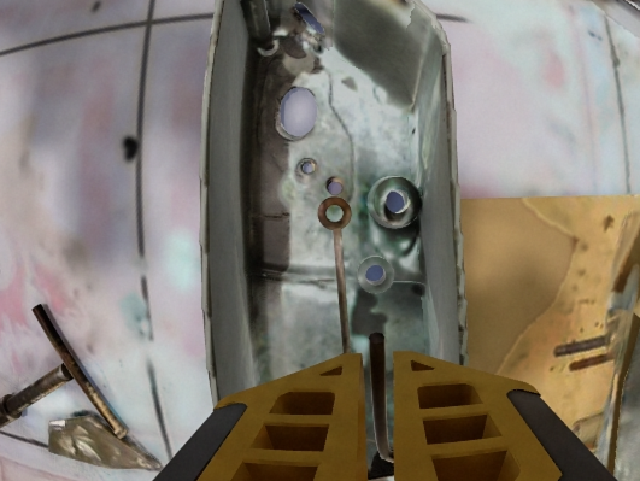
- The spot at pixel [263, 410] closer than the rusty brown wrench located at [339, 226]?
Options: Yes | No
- Yes
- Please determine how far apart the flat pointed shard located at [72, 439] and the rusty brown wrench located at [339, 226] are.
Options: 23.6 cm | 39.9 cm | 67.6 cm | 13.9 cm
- 23.6 cm
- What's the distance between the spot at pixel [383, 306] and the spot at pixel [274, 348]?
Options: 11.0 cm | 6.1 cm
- 6.1 cm
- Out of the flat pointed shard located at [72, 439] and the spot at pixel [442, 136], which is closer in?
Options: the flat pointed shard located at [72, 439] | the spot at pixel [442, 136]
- the spot at pixel [442, 136]
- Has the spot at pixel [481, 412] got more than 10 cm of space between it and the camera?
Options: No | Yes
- No
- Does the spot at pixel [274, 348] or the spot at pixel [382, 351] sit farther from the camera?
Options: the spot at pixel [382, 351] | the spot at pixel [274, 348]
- the spot at pixel [274, 348]
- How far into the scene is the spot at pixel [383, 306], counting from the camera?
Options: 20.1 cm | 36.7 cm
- 20.1 cm
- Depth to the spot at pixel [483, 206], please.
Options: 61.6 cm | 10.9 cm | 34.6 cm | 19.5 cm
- 19.5 cm
